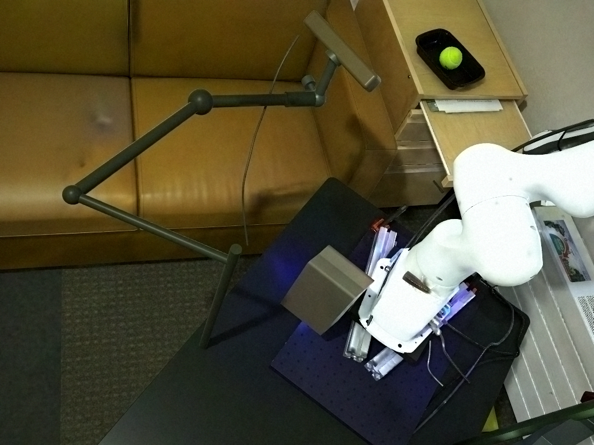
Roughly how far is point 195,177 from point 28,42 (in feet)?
2.053

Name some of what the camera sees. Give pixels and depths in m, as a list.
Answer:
- box (332,291): 0.988 m
- green ball (452,61): 1.689 m

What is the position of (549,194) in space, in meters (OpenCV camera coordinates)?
(0.397, -0.043, 0.882)

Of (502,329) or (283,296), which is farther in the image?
(502,329)

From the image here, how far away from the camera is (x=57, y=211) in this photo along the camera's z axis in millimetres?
1543

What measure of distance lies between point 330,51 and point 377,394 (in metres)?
0.684

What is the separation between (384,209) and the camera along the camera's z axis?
92.28 inches

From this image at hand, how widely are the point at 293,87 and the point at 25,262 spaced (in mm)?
1061

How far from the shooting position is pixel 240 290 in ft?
3.962

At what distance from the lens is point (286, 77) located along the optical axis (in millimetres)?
1982

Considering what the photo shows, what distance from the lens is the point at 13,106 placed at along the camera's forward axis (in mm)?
1639

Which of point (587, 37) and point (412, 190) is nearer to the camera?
point (587, 37)

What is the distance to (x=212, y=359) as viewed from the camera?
3.676 ft

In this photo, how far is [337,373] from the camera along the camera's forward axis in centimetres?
114.9

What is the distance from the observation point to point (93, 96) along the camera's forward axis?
5.703 feet

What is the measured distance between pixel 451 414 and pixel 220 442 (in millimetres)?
489

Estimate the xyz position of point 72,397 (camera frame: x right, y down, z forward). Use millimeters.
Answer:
(-685, 535, 1703)

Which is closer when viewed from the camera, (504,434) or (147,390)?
(504,434)
